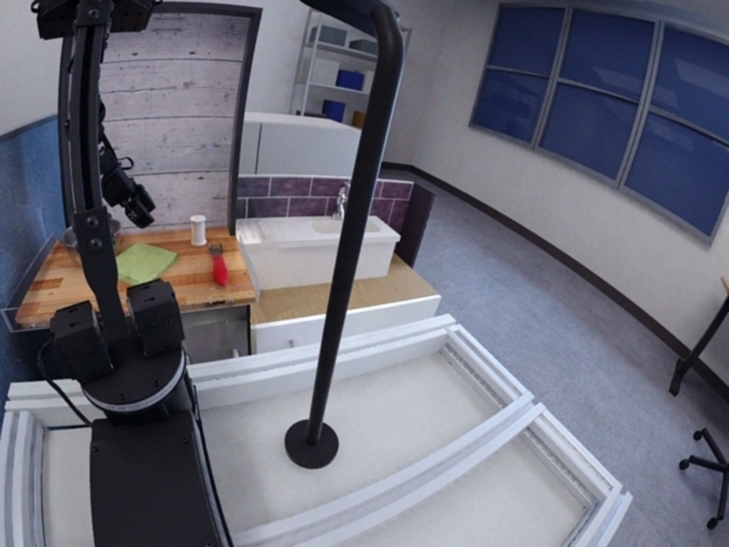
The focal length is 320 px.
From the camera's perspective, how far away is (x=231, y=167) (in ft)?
1.790

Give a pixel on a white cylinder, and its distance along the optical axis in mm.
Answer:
[196,230], 520 mm

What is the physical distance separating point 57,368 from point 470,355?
2.771ft

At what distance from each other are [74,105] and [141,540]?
10.61 inches

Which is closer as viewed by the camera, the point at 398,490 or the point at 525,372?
the point at 398,490

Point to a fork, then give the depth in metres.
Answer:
(217,260), 0.487 metres

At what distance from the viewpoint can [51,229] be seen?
1.622ft

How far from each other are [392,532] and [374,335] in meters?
0.262

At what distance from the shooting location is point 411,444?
345 mm

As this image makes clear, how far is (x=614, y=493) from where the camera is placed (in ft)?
0.812

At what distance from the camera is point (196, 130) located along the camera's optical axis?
489 millimetres

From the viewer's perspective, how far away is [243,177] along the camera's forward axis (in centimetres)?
62.1

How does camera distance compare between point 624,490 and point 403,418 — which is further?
point 624,490

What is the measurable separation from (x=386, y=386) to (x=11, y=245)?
0.697m

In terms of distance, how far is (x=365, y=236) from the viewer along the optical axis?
2.352 feet

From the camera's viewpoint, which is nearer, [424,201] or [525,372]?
[424,201]

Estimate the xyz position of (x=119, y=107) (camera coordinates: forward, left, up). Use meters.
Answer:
(0.390, 0.425, 0.289)

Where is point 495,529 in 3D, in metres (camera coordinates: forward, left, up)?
(0.253, -0.145, -0.282)

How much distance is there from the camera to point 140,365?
7.41 inches
